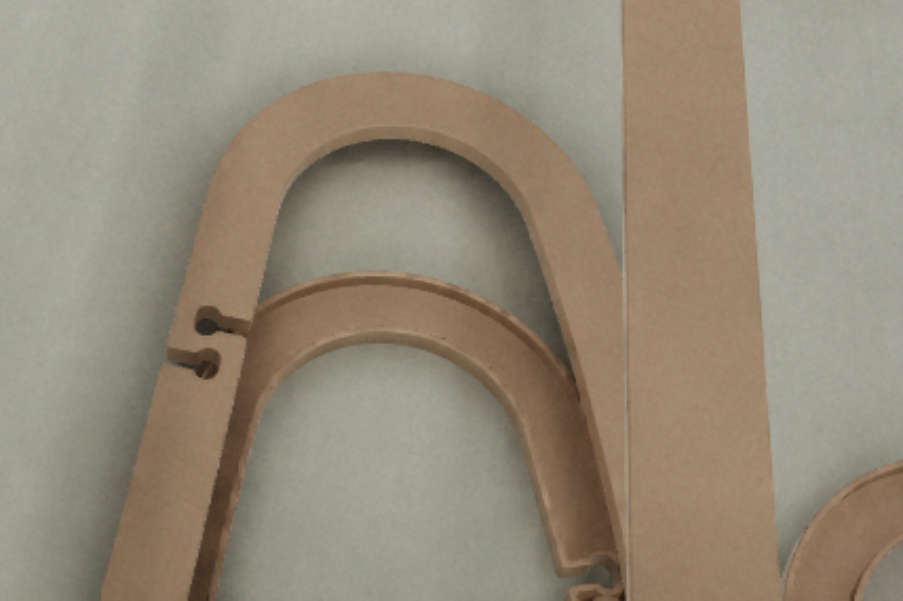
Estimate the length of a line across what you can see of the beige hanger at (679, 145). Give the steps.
True span ≈ 1.3 cm
Endpoints: (622, 147), (748, 144)
Span in the image = sqrt((748 - 622)^2 + (147 - 144)^2) = 126 px
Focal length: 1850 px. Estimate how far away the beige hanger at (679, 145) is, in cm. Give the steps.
Depth = focal length * true span / span in the image = 1850 * 1.3 / 126 = 19.1 cm
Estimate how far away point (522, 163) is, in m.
0.355
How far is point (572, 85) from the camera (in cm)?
38.9
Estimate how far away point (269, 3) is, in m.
0.386
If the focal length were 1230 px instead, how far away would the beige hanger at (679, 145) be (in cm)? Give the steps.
Depth = focal length * true span / span in the image = 1230 * 1.3 / 126 = 12.7 cm
